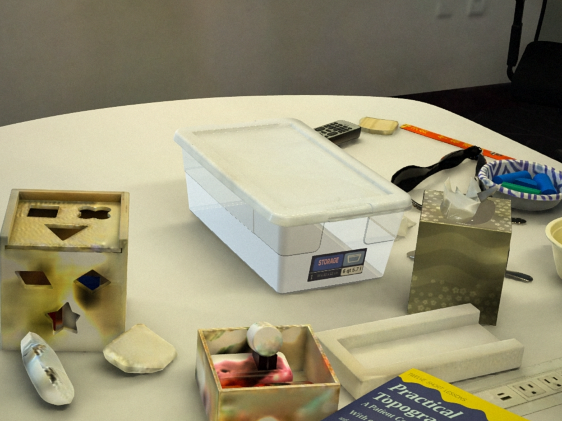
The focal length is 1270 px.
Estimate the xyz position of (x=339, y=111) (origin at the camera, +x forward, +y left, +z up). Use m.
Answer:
(2.310, -0.105, 0.180)

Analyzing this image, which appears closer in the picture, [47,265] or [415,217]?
[47,265]

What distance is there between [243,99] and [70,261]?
3.204ft

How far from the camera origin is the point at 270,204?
1.57 metres

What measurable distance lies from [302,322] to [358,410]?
27.2 centimetres

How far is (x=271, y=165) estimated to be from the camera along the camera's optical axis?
1.71 m

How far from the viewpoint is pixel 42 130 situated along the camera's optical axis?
210.3 centimetres

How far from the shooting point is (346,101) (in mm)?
2370

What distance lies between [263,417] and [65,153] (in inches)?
33.04

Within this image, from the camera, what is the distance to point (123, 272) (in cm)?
141.8

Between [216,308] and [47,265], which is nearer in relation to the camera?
[47,265]

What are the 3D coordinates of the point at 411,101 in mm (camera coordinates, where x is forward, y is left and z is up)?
(2397, -246, 206)

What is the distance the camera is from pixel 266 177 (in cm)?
167.0

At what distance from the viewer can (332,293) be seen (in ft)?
5.37

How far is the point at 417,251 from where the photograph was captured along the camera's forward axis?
1.56 m

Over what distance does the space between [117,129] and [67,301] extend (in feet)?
2.46

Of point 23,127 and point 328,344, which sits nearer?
point 328,344
